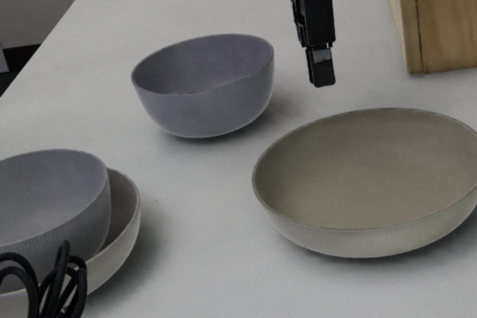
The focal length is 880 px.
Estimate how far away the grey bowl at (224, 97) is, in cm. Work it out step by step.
Actual size: about 15.4 cm
Edges: (141, 102), (274, 69)
Size in pixels = sqrt((274 - 141)^2 + (102 - 69)^2) = 137 px
Distance from the camera = focal length * actual size / size in pixels = 880 * 15.4 / 137 = 98.9 cm
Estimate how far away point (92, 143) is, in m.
1.052
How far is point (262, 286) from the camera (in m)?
0.751
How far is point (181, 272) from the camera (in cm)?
79.0
